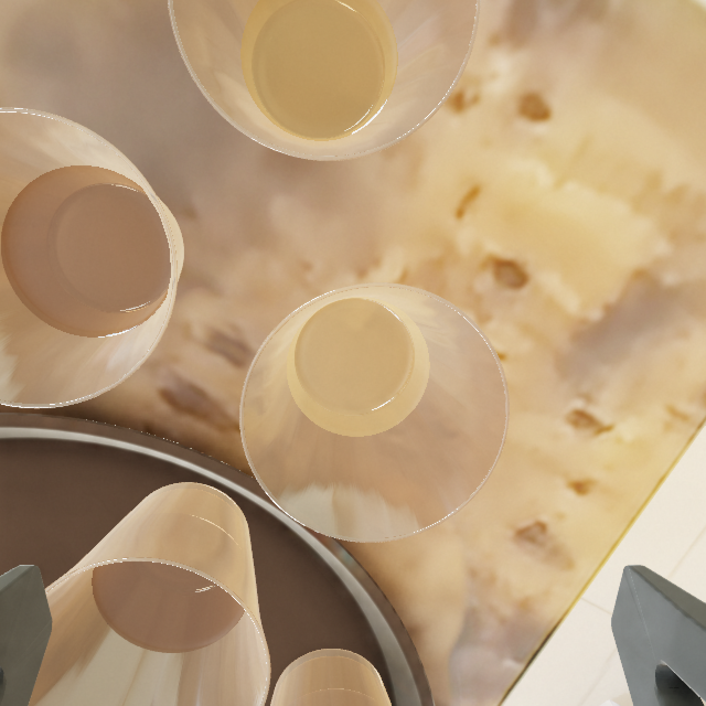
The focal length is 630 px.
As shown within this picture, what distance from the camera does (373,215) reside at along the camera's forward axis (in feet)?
0.824

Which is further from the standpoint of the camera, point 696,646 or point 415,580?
point 415,580

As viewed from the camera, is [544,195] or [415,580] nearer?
[544,195]

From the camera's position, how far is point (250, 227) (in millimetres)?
248

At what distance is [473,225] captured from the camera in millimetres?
255

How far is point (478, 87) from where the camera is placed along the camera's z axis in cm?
24.4

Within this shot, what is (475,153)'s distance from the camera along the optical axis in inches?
9.81

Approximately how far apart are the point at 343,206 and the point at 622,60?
4.82 inches

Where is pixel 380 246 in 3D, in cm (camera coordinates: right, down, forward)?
(1.1, -4.3, 25.4)

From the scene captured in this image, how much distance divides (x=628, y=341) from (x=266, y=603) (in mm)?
195

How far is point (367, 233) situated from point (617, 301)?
0.110 meters

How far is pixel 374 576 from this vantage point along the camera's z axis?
28.5 centimetres

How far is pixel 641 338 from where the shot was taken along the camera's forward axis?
10.66 inches

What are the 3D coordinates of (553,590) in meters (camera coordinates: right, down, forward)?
(0.093, 0.111, 0.294)

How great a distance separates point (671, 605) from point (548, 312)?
0.187 metres

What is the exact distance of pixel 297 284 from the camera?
0.255 meters

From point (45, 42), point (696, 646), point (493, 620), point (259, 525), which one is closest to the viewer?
point (696, 646)
